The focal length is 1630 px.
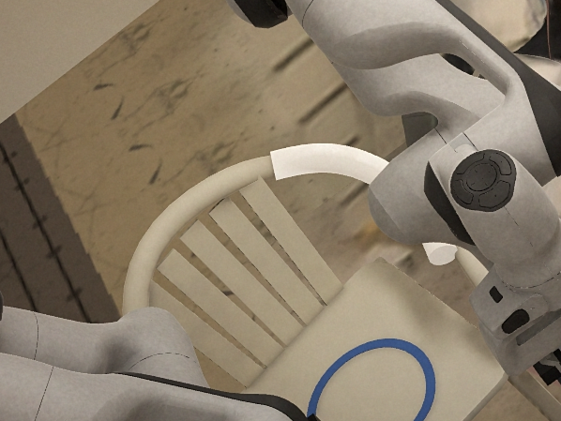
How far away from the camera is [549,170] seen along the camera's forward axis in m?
1.68

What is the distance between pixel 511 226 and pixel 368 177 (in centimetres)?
120.9

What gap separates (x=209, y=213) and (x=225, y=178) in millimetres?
70

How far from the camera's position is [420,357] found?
110.40 inches

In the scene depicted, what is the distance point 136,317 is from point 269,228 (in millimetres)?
818

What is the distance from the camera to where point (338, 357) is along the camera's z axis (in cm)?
290.8

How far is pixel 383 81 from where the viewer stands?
196.2 cm

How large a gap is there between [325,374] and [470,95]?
1.04 metres

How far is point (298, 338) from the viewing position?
2.99 m

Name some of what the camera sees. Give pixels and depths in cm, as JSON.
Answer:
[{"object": "blue curved strip", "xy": [431, 393], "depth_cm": 274.6}]

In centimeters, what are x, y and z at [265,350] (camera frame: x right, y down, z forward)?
(-2.7, 25.5, 296.9)

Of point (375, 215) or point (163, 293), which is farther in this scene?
point (163, 293)

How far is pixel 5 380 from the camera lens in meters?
1.73

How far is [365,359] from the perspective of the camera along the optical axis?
113.05 inches

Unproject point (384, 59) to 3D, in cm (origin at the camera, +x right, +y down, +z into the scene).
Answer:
(11.3, -16.5, 177.3)

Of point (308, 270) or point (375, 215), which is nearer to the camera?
point (375, 215)

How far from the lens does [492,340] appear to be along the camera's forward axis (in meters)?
1.71

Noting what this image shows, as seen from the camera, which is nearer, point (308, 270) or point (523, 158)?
point (523, 158)
